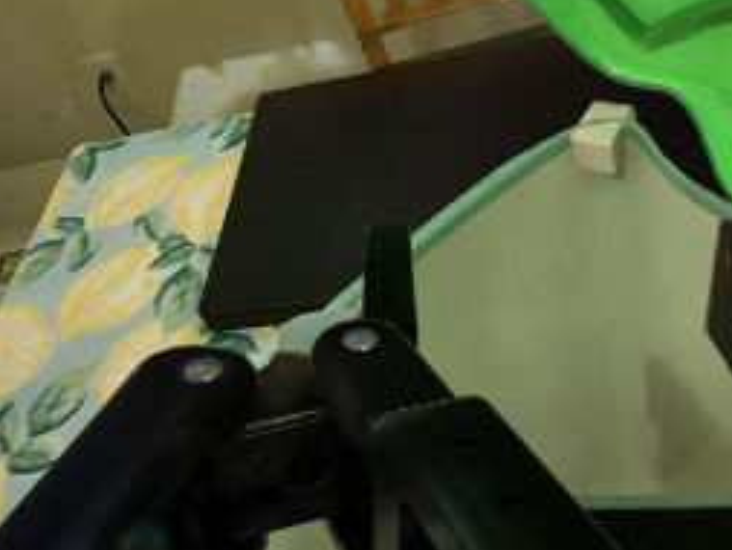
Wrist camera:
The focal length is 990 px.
Q1. How far away does pixel (x=687, y=293) sit from the point where this was shot?
A. 10 centimetres
B. 17 centimetres
C. 6 centimetres
D. 30 centimetres
A1. D.

Q2. What distance separates pixel (x=267, y=33) from the camera?
A. 173 centimetres
B. 109 centimetres
A2. A.

Q3. please estimate depth for pixel (x=664, y=238)
A. 30 centimetres
B. 12 centimetres
C. 8 centimetres
D. 19 centimetres
A3. A.

Q4. Depth of pixel (x=623, y=545) from the viewer?
A. 9 centimetres
B. 15 centimetres
C. 46 centimetres
D. 27 centimetres
A4. A.

Q5. How much distance separates the camera from pixel (x=189, y=435)?
A. 45 centimetres
B. 22 centimetres
C. 11 centimetres
A5. C.

Q6. From this vantage point, how far off is pixel (x=114, y=105)?
A. 189 centimetres
B. 330 centimetres
A6. A.

Q7. Between pixel (x=716, y=4) and pixel (x=114, y=105), how far is it?
A. 51 centimetres
B. 174 centimetres
C. 94 centimetres
D. 27 centimetres
A7. B.

